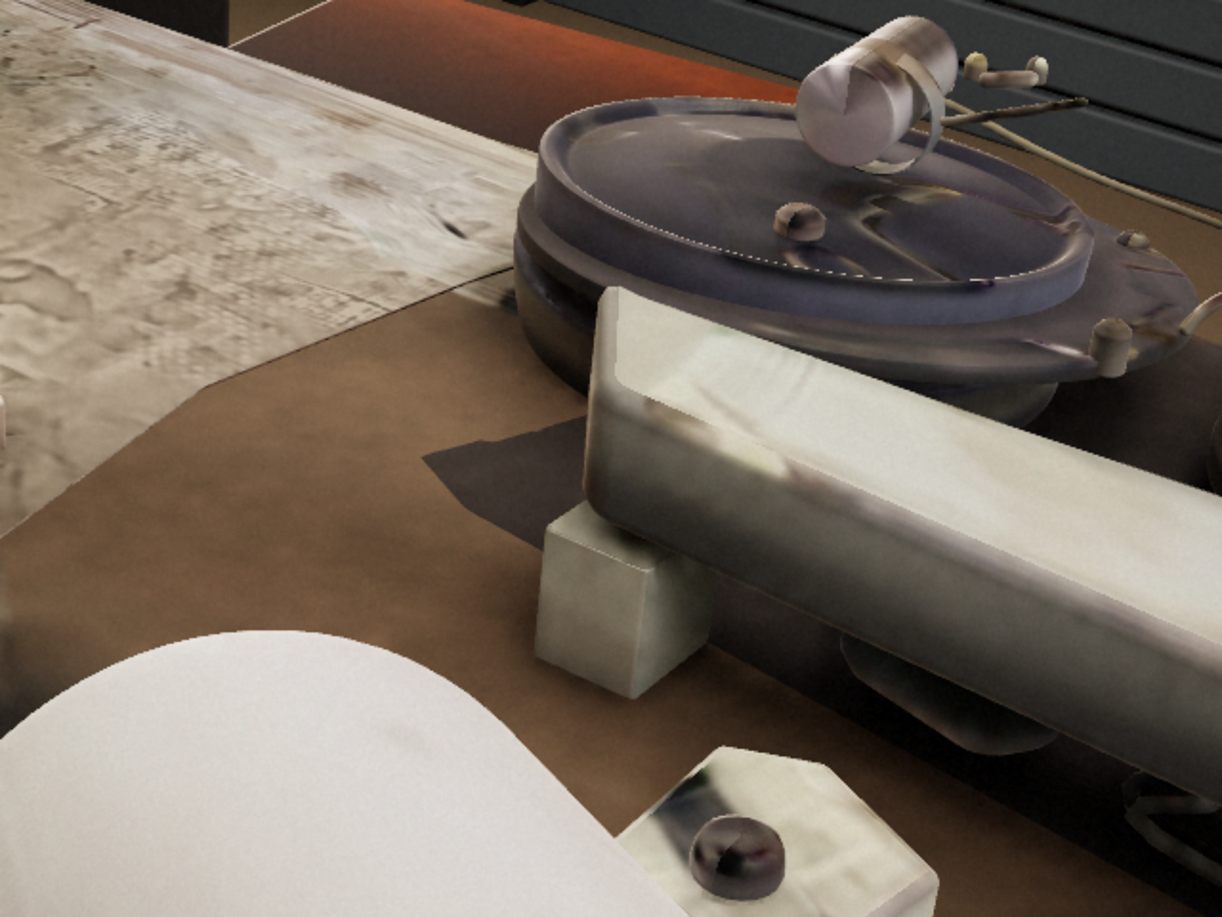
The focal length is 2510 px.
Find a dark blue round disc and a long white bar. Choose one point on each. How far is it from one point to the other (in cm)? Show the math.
Dark blue round disc: at (974, 255), depth: about 60.7 cm
Long white bar: at (1119, 575), depth: about 44.0 cm
Gap across the image: about 7.0 cm
Depth gap = 60.7 - 44.0 = 16.7 cm
Distance = sqrt(gap across the image^2 + depth gap^2) = sqrt(7.0^2 + 16.7^2) = 18.1 cm
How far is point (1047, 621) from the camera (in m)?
0.437
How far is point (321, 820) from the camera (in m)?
0.314
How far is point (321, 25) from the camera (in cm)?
179.3
